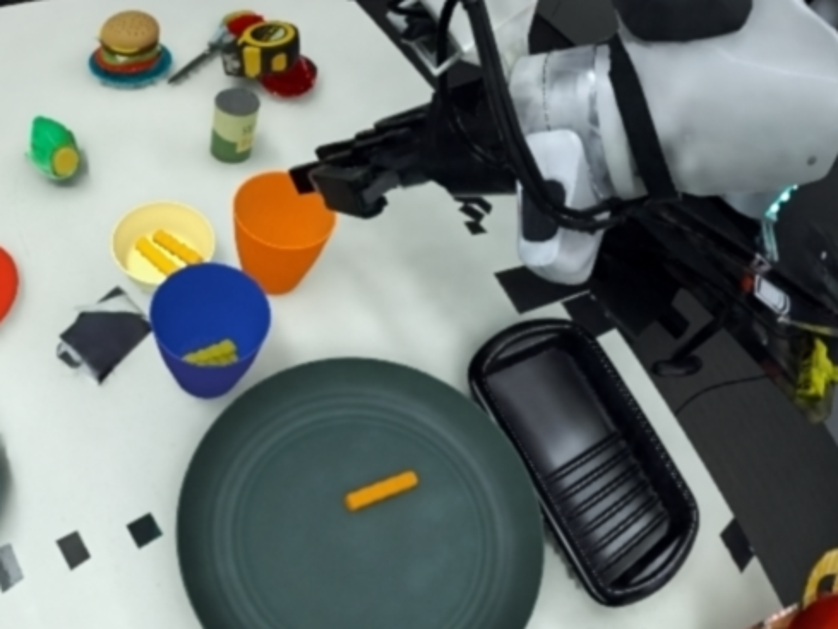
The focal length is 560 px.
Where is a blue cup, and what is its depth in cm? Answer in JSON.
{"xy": [235, 305], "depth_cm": 38.5}
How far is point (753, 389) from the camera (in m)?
1.737
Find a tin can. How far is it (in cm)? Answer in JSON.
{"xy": [228, 117], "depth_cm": 47.9}
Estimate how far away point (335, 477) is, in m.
0.373
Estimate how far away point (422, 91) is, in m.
0.702
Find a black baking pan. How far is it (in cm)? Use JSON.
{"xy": [633, 484], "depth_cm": 44.8}
